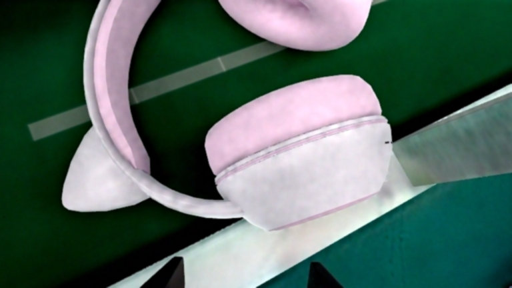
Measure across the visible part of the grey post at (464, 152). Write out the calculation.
Physical span ≈ 4.1 cm
Opposite edges: (450, 116), (474, 177)
Span in pixels = √((474 − 450)² + (177 − 116)²) = 66 px
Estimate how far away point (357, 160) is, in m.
0.144
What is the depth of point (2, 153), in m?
0.193
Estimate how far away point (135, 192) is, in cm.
17.2
